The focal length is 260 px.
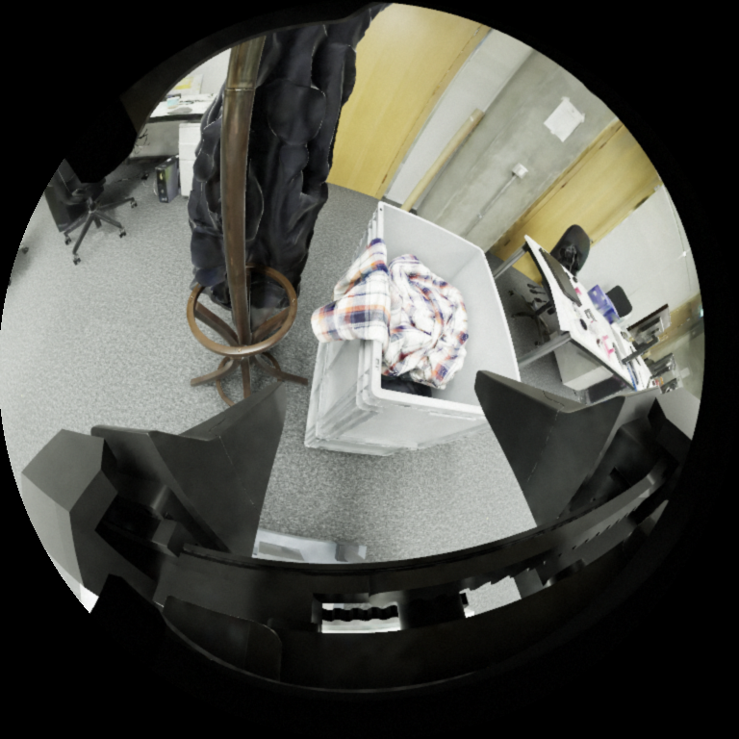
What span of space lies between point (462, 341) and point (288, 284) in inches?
20.81

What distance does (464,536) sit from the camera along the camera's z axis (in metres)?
1.089

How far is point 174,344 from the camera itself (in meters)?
0.935

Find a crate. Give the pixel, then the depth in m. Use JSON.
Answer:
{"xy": [358, 445], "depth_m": 0.938}

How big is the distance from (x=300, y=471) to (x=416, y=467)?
544mm

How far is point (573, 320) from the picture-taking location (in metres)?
0.966

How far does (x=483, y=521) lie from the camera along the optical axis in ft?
3.820

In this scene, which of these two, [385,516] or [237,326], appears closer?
[237,326]

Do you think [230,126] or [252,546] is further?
[230,126]

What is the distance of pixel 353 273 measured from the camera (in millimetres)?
530

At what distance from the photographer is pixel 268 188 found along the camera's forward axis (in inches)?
14.76

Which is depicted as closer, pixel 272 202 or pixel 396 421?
pixel 272 202

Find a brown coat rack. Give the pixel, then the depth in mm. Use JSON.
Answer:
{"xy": [235, 213], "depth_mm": 314}

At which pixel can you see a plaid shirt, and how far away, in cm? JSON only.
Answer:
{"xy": [413, 305], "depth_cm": 66.4}

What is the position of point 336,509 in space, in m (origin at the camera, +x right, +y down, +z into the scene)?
(-0.138, 0.580, 0.947)

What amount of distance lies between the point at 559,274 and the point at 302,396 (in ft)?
5.007

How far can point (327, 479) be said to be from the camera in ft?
3.239

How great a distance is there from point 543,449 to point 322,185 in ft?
1.925

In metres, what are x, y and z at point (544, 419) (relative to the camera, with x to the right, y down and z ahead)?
(0.056, 0.016, 0.068)

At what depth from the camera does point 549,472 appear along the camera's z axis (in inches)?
2.53
